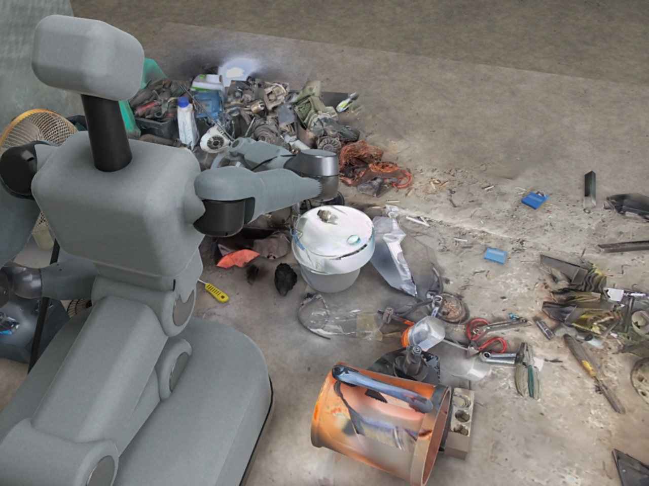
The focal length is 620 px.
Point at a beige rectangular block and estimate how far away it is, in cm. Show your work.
Location: (460, 395)
Edge pixels: (455, 457), (464, 388)
Size in the image = sqrt((464 - 455)^2 + (457 - 388)^2) = 70 px
True size ≈ 18.4 cm
Depth = focal length * true size / size in the image = 620 * 18.4 / 70 = 163.0 cm
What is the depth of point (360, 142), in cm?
233.8
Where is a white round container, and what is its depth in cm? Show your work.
Location: (338, 237)
Edge pixels: (332, 205), (332, 292)
Size in the image = 292 - 205 = 87 px
True size ≈ 27.7 cm
Depth = focal length * true size / size in the image = 620 * 27.7 / 87 = 197.4 cm
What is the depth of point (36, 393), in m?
1.467
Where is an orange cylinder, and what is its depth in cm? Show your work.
Location: (363, 407)
Edge pixels: (366, 463), (391, 376)
Size in the image = sqrt((391 - 366)^2 + (463 - 376)^2) = 91 px
True size ≈ 21.1 cm
Depth = focal length * true size / size in the image = 620 * 21.1 / 91 = 143.8 cm
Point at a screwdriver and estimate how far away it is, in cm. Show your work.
Location: (573, 343)
Edge pixels: (564, 334), (618, 412)
Size in the image = sqrt((618 - 564)^2 + (412 - 334)^2) = 95 px
True size ≈ 26.0 cm
Depth = focal length * true size / size in the image = 620 * 26.0 / 95 = 169.7 cm
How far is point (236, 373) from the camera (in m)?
1.492
